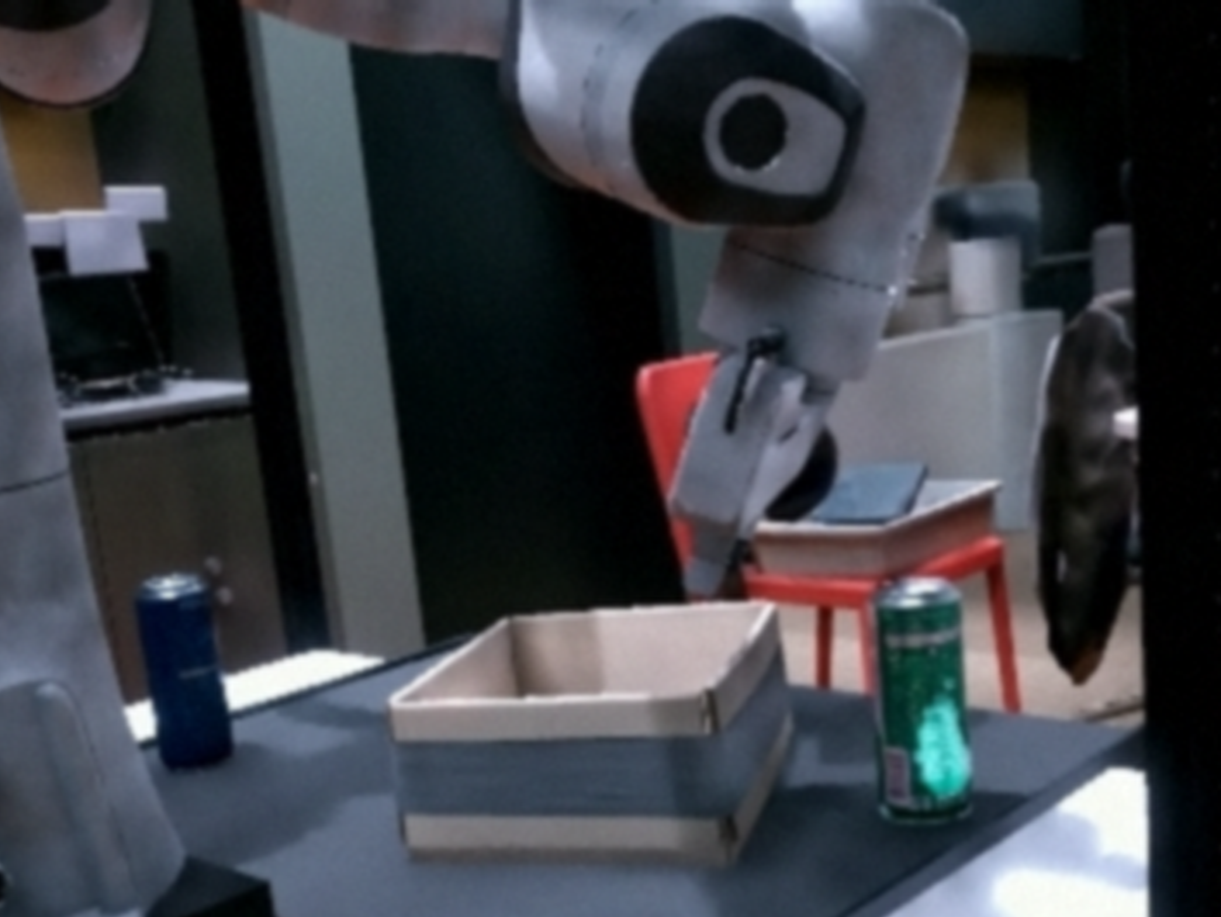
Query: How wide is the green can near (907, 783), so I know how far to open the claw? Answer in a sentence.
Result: That'd be about 5.2 centimetres.
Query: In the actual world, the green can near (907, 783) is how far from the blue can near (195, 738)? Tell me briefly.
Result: Around 52.0 centimetres.
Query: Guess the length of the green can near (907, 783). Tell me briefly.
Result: Around 14.1 centimetres, longest side.
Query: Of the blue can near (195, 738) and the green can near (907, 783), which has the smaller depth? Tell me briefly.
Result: Should be the green can.
